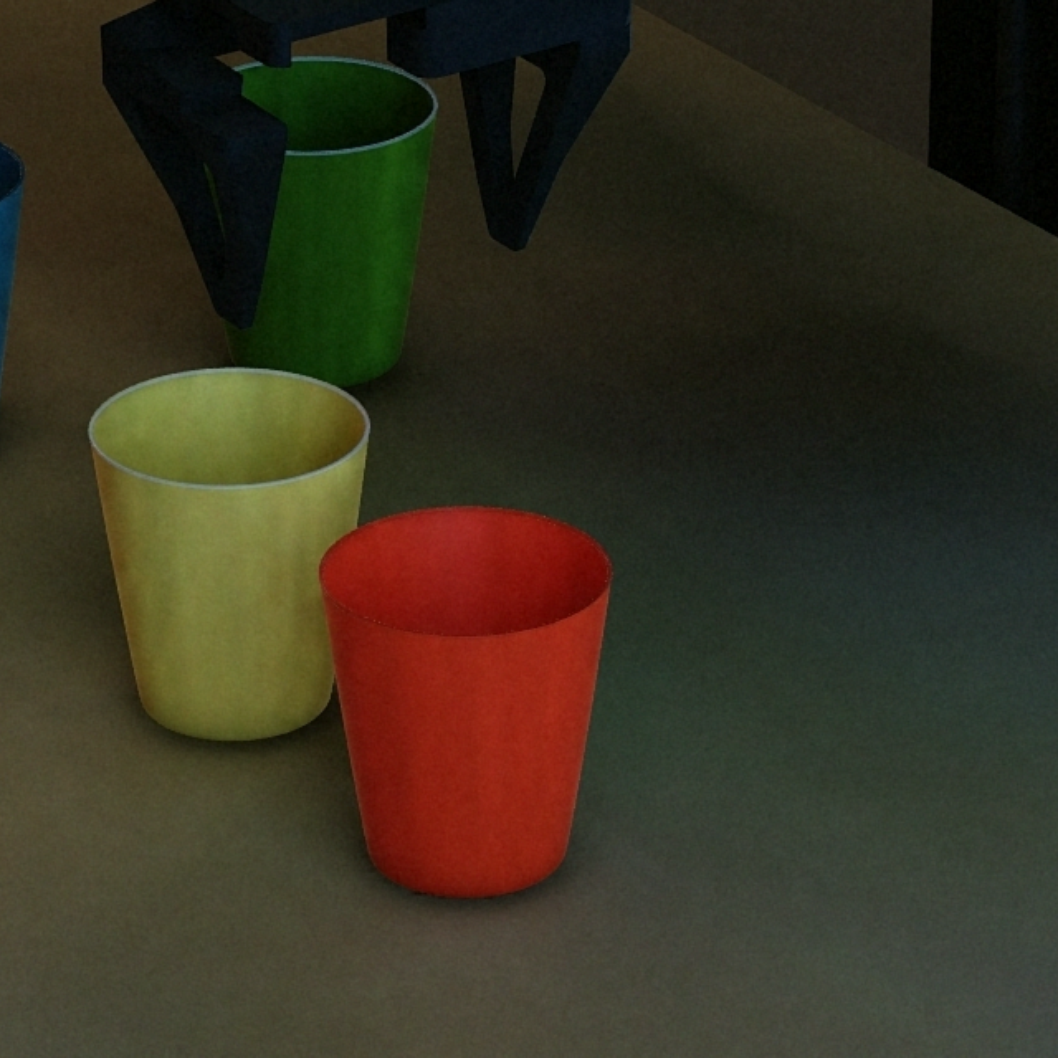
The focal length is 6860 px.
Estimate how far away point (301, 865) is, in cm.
185.1
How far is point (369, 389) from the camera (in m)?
2.126
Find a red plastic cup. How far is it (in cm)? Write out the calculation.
Location: (509, 710)
Endpoints: (465, 505), (465, 897)
Apparent size = 897 - 505 = 392 px
Actual size ~ 10.8 cm
Distance from the camera = focal length * actual size / apparent size = 6860 * 10.8 / 392 = 189.0 cm
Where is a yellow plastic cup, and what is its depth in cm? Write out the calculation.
Location: (215, 564)
Endpoints: (218, 368), (285, 732)
Apparent size = sqrt((285 - 218)**2 + (732 - 368)**2) = 370 px
Actual size ~ 10.6 cm
Distance from the camera = focal length * actual size / apparent size = 6860 * 10.6 / 370 = 196.5 cm
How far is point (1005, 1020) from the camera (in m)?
1.777
